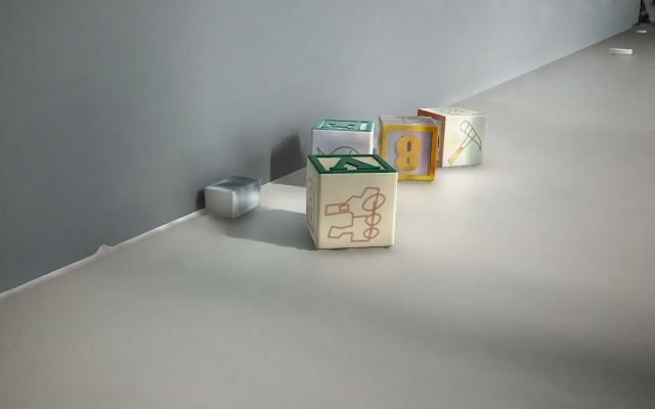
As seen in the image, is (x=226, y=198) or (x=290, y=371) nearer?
(x=290, y=371)

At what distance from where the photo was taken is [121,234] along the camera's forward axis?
24.1 centimetres

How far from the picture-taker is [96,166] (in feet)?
0.738

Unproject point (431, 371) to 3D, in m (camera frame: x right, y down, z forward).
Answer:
(0.026, 0.043, 0.164)

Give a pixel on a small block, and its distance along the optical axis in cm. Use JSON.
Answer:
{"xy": [233, 201], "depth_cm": 27.2}

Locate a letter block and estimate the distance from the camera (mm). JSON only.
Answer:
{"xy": [364, 181], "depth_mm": 236}

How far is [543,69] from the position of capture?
104.9 cm

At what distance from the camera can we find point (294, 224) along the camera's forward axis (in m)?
0.271

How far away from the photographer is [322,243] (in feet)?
0.790

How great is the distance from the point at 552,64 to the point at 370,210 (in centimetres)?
100.4

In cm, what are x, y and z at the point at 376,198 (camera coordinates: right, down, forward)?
(1.8, -0.2, 23.9)

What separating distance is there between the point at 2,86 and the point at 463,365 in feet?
0.498

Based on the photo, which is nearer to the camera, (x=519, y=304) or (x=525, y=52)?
(x=519, y=304)

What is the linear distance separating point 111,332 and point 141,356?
1.7 cm

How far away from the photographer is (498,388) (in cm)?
15.7

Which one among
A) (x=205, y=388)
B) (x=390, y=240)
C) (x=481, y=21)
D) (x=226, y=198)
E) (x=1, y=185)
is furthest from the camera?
(x=481, y=21)

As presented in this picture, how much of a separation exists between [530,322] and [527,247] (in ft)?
0.215

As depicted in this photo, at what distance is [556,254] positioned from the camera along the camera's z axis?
0.806 feet

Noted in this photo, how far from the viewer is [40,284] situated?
0.680 feet
